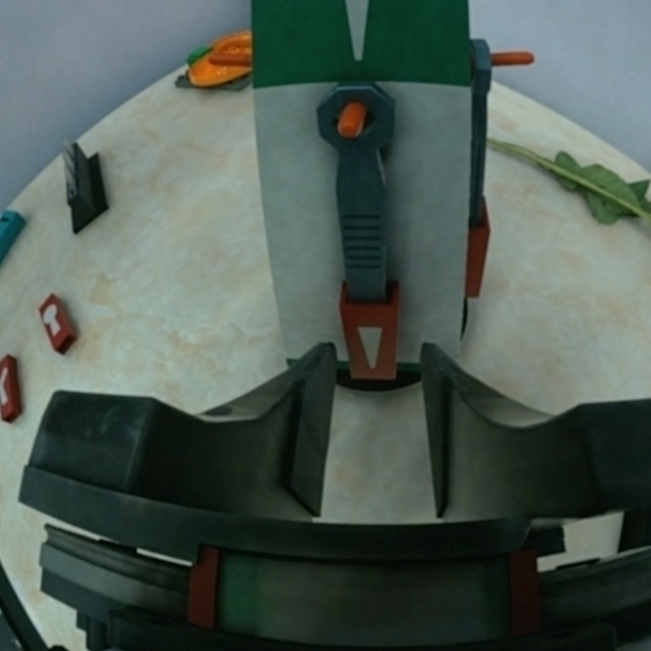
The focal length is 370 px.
farther item, the black stand @ (82,210) vs the red rectangular holder @ (367,331)	The black stand.
point (89,142) farther than point (445,71) by	336 mm.
distance from camera to point (137,132)	382 mm.
point (246,389) depth value	221 mm.
estimated 3D distance, point (246,389) to the black stand @ (82,210)	258 mm.
